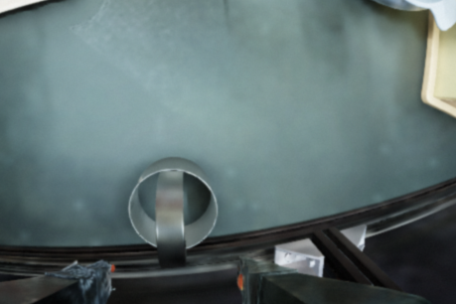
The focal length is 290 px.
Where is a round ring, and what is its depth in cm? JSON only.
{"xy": [170, 174], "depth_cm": 16.1}
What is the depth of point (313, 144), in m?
0.203
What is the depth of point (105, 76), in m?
0.195
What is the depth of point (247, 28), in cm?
19.2
